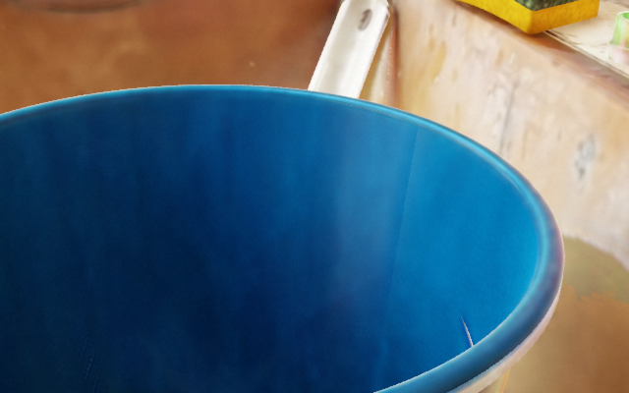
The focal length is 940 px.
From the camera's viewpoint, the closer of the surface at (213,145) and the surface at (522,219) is the surface at (522,219).
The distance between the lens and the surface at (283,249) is 0.525m.
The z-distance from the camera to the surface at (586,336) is 0.485m.
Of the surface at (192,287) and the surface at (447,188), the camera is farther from the surface at (192,287).
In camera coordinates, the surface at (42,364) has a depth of 0.496m.
